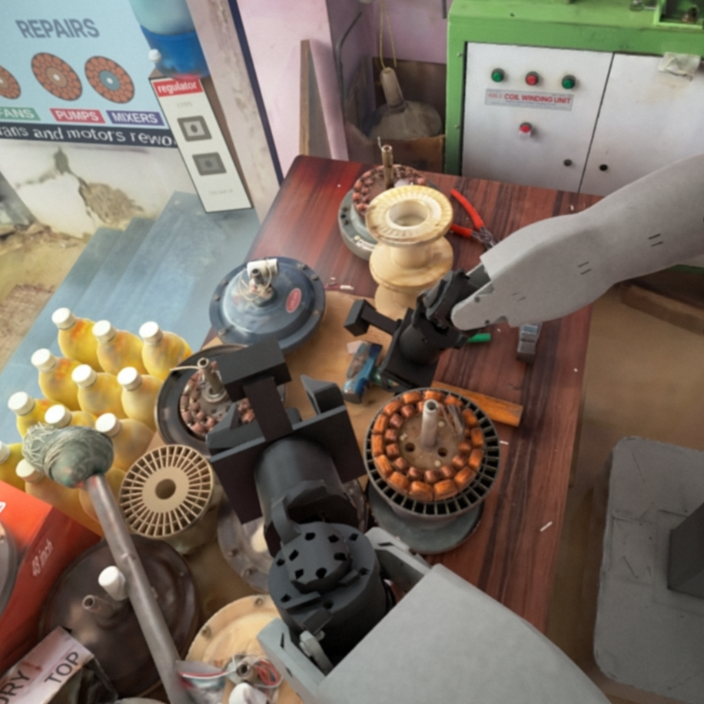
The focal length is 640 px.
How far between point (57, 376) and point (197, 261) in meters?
1.31

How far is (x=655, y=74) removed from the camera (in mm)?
1275

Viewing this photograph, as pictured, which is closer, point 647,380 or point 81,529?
point 81,529

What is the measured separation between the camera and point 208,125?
205.7 cm

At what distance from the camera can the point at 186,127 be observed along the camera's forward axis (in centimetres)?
206.2

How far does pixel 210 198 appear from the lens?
7.650ft

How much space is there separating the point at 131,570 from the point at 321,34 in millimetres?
1321

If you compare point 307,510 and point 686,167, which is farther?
point 686,167

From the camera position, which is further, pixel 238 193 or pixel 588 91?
pixel 238 193

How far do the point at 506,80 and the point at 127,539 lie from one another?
119.0 cm

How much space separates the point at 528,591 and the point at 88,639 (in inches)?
20.93

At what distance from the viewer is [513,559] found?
0.82 meters

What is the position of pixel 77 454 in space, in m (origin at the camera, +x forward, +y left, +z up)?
(0.813, 0.346, -0.129)

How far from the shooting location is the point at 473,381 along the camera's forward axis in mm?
957

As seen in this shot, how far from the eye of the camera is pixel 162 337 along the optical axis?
3.322 ft

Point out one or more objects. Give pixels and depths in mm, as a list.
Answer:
- box (69, 700): 709 mm
- cream plastic spool (412, 265): 930 mm
- green headed pole (64, 462): 807 mm
- wooden handled hammer (353, 391): 927 mm

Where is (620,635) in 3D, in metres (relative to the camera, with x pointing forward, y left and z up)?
(1.208, -0.507, -0.535)

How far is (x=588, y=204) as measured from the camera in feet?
3.65
